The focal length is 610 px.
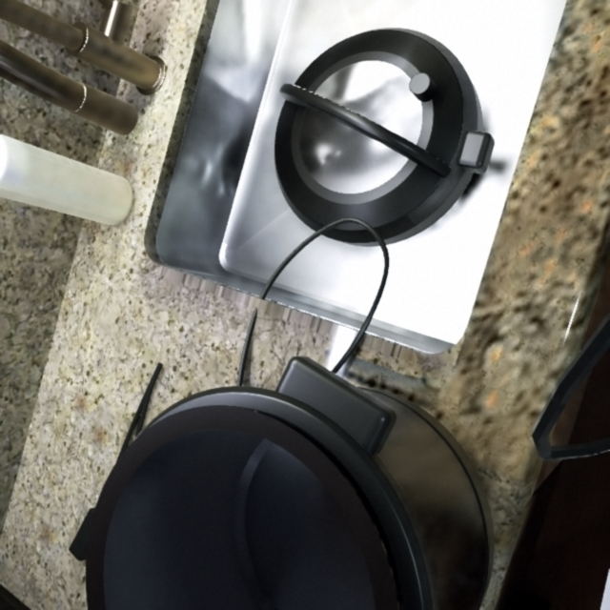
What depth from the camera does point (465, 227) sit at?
70.4 centimetres

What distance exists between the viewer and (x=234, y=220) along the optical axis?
860 mm

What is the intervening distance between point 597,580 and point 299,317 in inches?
39.54

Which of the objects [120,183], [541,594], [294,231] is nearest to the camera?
[120,183]

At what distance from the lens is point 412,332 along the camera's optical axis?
0.713 meters

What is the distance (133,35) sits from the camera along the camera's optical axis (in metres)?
0.782

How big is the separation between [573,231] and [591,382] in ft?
2.855

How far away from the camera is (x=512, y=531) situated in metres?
0.520

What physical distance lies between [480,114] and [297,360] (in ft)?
1.426

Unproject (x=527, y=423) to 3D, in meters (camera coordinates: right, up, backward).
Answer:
(0.188, -0.100, -0.516)

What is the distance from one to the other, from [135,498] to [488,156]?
0.491 meters

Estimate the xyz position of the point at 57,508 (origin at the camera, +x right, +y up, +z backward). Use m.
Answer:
(-0.315, -0.259, -0.780)

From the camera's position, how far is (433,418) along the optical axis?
537mm

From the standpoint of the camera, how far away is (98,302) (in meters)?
0.774

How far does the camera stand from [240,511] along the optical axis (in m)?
0.585

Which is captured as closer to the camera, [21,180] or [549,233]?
[549,233]

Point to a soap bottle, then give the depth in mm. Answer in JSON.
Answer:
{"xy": [57, 172], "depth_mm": 659}

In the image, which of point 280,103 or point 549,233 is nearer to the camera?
point 549,233

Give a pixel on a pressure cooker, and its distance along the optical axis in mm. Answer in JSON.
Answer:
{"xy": [443, 526], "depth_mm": 411}
